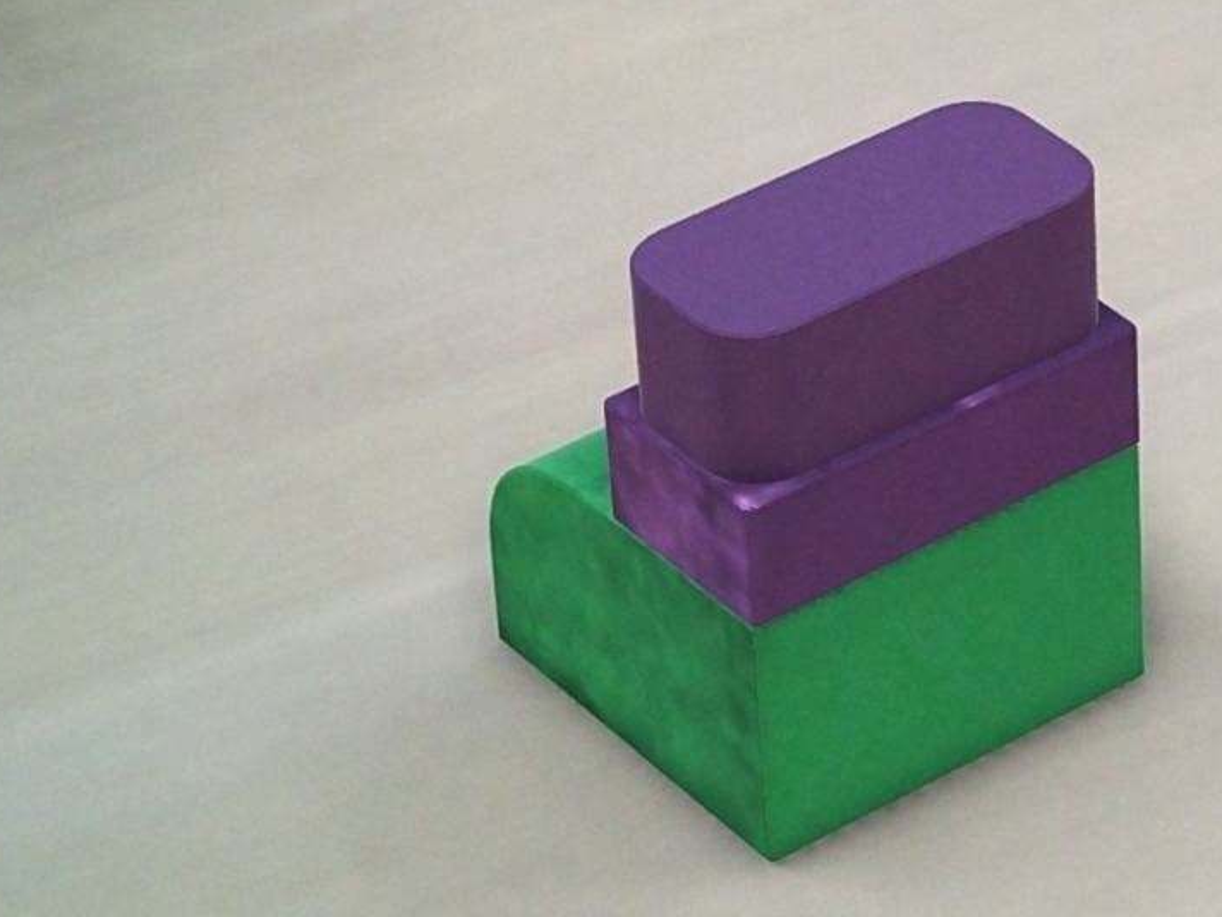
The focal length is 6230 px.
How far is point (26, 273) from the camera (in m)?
0.918
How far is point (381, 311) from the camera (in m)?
0.907
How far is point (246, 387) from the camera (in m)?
0.892
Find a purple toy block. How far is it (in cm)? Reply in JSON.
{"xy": [879, 308], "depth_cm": 76.8}
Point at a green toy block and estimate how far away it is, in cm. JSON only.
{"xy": [622, 641], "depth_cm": 81.0}
